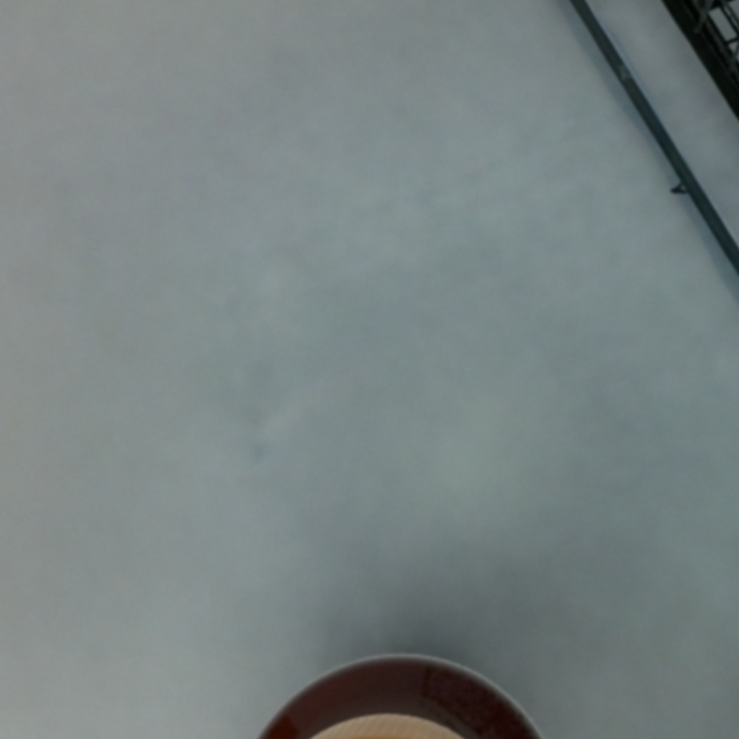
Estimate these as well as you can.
In this image, the depth of the spot at pixel x=531, y=706 is roughly 231mm.
The spot at pixel x=107, y=614 lies at roughly 249mm from the camera.
The camera is separated from the black wire rack at x=731, y=86 by 229mm.
The distance separating the black wire rack at x=731, y=86 and the spot at pixel x=531, y=706 is roughly 153mm.
The distance from the camera to the spot at pixel x=717, y=658 comes out to 230mm.
From the lens, the spot at pixel x=631, y=360 is about 257mm away.
